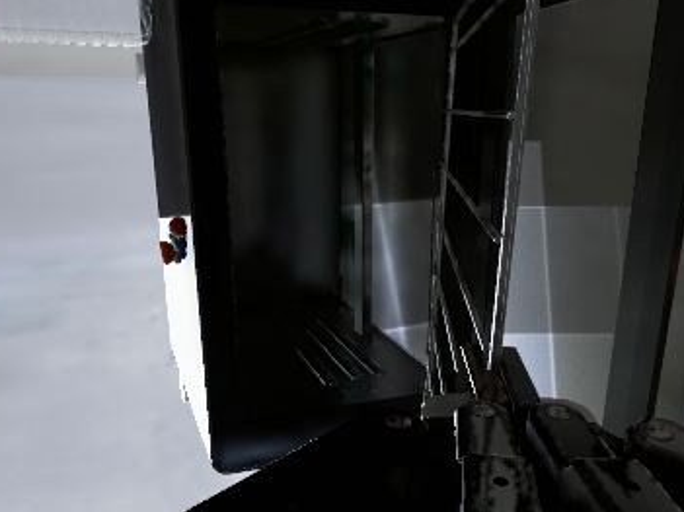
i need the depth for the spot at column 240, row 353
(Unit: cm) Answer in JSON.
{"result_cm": 47}
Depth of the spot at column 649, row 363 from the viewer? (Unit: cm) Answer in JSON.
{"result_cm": 21}
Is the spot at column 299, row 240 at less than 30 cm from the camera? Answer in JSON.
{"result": false}
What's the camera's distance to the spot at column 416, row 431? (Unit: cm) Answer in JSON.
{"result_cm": 11}
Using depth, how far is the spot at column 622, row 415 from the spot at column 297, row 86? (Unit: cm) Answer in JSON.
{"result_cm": 40}
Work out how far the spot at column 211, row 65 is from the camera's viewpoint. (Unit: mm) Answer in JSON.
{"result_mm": 313}
